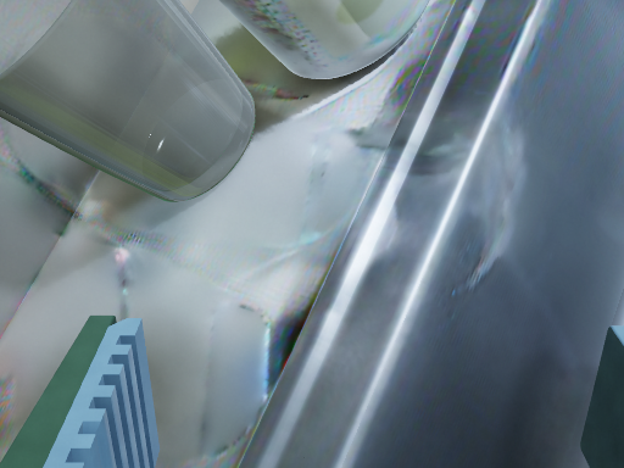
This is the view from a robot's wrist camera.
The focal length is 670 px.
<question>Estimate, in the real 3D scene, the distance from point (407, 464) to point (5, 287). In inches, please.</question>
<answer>That's roughly 9 in.</answer>
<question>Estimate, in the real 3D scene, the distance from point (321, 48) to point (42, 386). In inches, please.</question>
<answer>That's roughly 7 in.</answer>
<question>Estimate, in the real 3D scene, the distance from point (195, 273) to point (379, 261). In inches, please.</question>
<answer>That's roughly 3 in.</answer>
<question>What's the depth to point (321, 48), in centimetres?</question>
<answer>Point (321, 48) sits about 25 cm away.</answer>
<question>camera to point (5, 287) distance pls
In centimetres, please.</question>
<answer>Looks like 33 cm.</answer>
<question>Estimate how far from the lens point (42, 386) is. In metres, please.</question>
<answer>Depth: 0.29 m.</answer>
